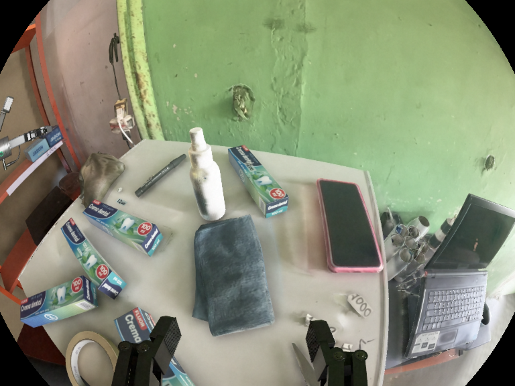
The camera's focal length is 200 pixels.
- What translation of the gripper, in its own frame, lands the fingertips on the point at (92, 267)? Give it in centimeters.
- Left: 21.5 cm, down: 4.3 cm, forward: 9.1 cm.
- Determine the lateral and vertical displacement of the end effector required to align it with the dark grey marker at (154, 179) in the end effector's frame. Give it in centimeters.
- Left: 20.5 cm, up: 5.3 cm.
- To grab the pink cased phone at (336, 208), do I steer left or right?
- Right.
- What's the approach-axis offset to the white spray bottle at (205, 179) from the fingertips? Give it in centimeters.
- Around 17.1 cm.
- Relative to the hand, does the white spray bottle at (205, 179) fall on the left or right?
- Left.
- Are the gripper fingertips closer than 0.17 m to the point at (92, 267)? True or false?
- False.
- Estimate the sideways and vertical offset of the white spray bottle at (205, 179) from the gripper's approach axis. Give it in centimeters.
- Left: 5.9 cm, up: 6.4 cm.
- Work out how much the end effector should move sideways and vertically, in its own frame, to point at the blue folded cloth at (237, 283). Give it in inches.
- Left: 0.6 in, down: 1.8 in.
